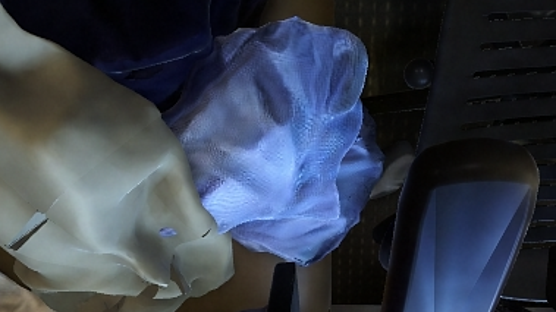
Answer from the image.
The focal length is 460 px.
Operator: Work out which of the light blue cloth @ (235, 106) and the black office chair @ (487, 188) is closer to the camera.
Robot: the black office chair
Operator: From where the camera sits, does the point at (43, 60) lie nearer than the point at (478, 251)?
Robot: no
Operator: I'm trying to tell which is farther from the camera, the point at (300, 265) or the point at (420, 194).
Robot: the point at (300, 265)
Operator: what is the distance from camera to the point at (56, 226) minus the distance to the point at (471, 248)
Robot: 15.2 cm
Operator: From where this photo was taken, how far away is the point at (427, 141)?
Robot: 44.4 cm
